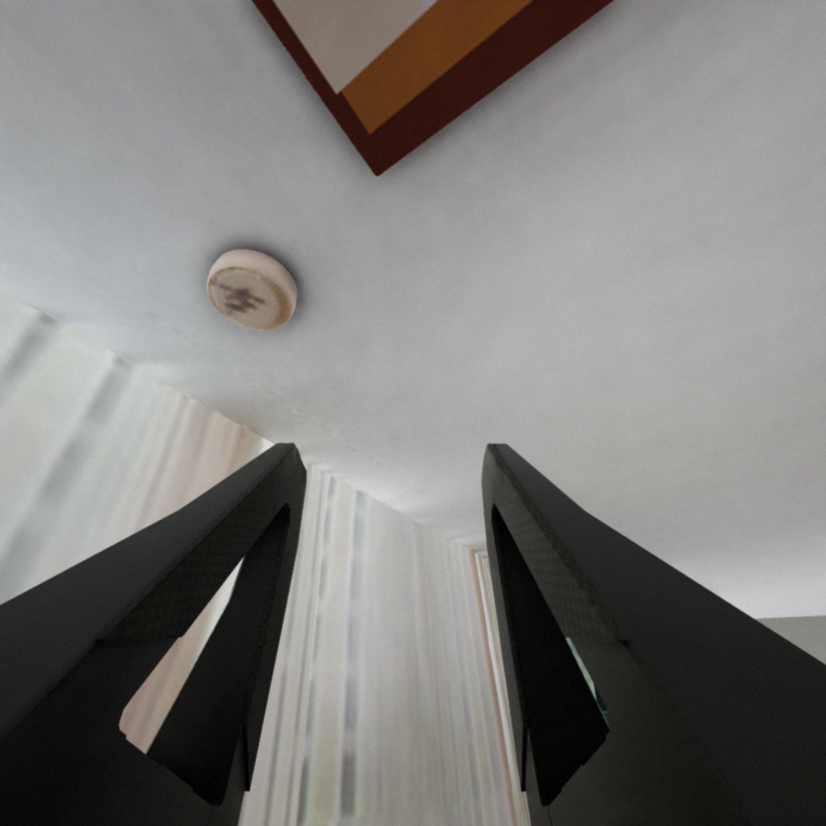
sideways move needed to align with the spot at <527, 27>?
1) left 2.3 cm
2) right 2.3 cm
2
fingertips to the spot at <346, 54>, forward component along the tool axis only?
1.7 cm
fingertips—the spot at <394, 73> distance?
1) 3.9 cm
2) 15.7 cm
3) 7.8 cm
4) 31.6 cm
3
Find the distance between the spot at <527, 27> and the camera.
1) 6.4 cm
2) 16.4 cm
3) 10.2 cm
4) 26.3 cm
1
